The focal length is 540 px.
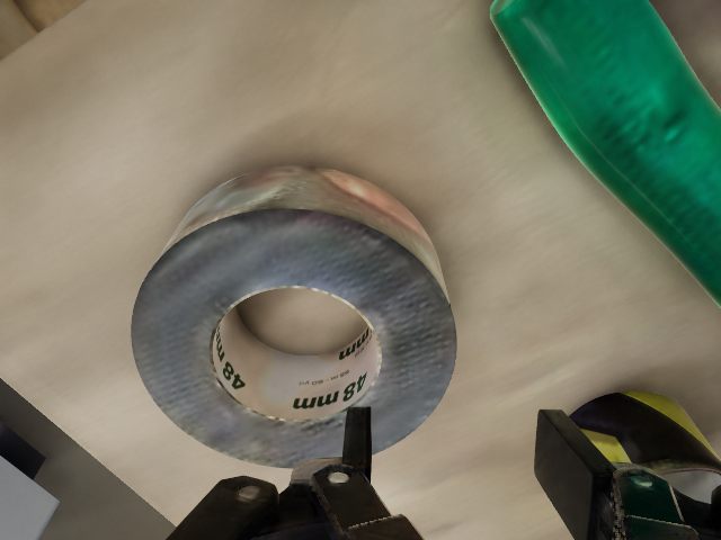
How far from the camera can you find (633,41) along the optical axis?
0.184 meters

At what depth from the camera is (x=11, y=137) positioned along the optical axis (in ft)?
0.752

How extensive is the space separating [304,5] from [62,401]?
0.824ft

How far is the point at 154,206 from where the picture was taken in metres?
0.246

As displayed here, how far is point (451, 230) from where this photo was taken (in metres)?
0.254

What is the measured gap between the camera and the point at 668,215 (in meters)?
0.217

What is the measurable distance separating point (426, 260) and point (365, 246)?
1.10 inches

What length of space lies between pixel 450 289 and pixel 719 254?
11.6cm

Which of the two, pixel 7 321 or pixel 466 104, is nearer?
pixel 466 104

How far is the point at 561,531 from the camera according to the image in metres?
0.374

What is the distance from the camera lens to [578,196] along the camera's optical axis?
24.6cm

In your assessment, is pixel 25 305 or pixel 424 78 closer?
pixel 424 78

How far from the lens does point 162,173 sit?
0.782 ft

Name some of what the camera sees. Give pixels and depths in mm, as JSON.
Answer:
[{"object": "duct tape roll", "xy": [179, 311], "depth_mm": 218}]

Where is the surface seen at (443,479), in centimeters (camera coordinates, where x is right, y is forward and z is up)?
(5.3, 34.5, -13.5)

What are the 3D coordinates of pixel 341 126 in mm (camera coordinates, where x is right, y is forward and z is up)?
(-8, 229, 61)

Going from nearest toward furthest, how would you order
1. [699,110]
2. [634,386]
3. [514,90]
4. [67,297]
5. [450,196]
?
1. [699,110]
2. [514,90]
3. [450,196]
4. [67,297]
5. [634,386]

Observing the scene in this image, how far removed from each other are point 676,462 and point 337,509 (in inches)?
9.19
